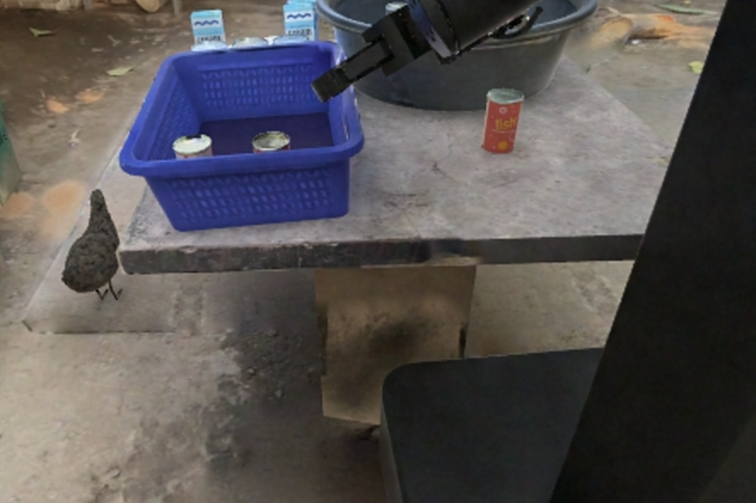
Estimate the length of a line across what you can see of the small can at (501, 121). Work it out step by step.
Actual size: about 10.0 cm
Edges: (496, 154), (507, 88)
Size in the image = sqrt((507 - 496)^2 + (154 - 88)^2) = 67 px
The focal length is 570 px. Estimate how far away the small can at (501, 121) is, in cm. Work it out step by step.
Distance = focal length * actual size / size in the image = 570 * 10.0 / 67 = 85.1 cm
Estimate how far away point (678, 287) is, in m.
0.52
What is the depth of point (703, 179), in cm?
47.8
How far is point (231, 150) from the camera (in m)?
0.92
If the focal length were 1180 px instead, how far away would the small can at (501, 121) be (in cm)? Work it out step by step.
Distance = focal length * actual size / size in the image = 1180 * 10.0 / 67 = 176.1 cm
